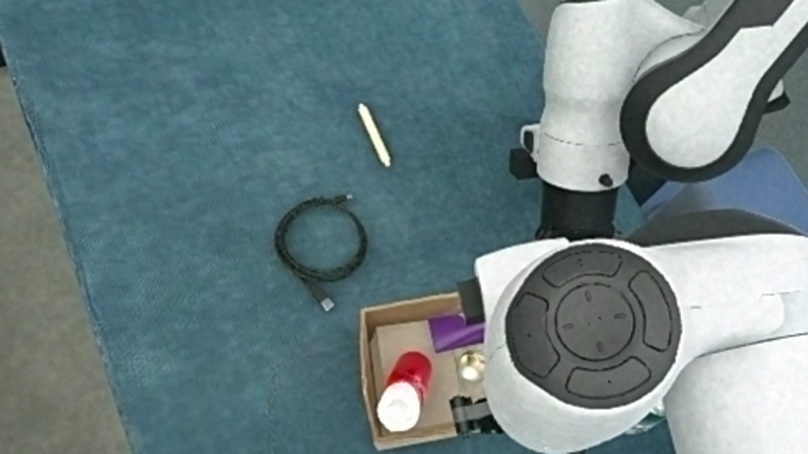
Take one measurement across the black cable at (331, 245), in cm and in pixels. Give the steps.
Physical size ≈ 11.2 cm
Endpoints: (296, 206), (355, 271)
Size in the image = sqrt((355 - 296)^2 + (271 - 206)^2) = 88 px
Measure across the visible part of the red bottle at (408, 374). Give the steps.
Physical size ≈ 4.1 cm
Endpoints: (393, 367), (429, 384)
Size in the image = sqrt((429 - 393)^2 + (384 - 367)^2) = 40 px
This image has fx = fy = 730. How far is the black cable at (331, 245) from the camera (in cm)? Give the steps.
Distance from the camera = focal length * physical size / size in the image = 730 * 11.2 / 88 = 92.9 cm
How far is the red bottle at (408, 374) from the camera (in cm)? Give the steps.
Distance from the camera = focal length * physical size / size in the image = 730 * 4.1 / 40 = 74.8 cm
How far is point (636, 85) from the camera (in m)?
0.56
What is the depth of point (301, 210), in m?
0.92
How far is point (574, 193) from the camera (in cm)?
68.6
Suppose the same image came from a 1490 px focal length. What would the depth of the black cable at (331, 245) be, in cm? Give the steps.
Distance from the camera = focal length * physical size / size in the image = 1490 * 11.2 / 88 = 189.6 cm
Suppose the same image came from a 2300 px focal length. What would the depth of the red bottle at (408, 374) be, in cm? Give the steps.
Distance from the camera = focal length * physical size / size in the image = 2300 * 4.1 / 40 = 235.8 cm
